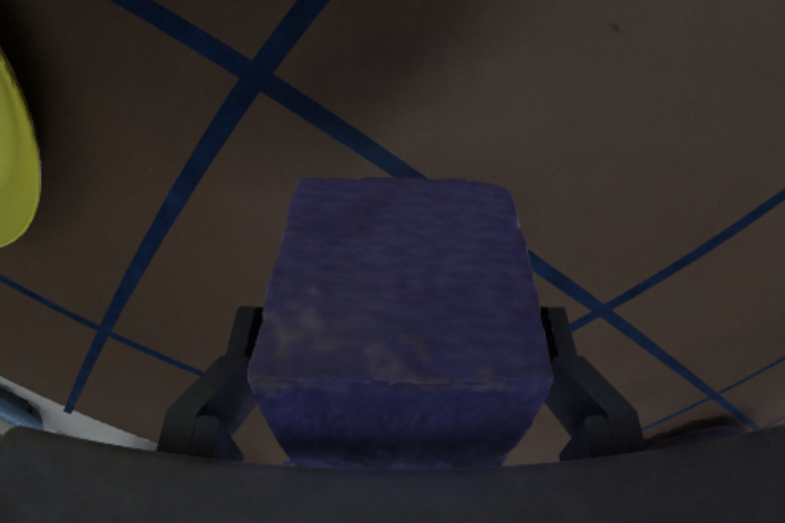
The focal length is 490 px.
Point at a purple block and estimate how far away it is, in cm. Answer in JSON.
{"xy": [432, 274], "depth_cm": 10.2}
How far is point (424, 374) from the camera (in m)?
0.085
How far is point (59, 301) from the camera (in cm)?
28.7
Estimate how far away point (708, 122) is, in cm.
19.0
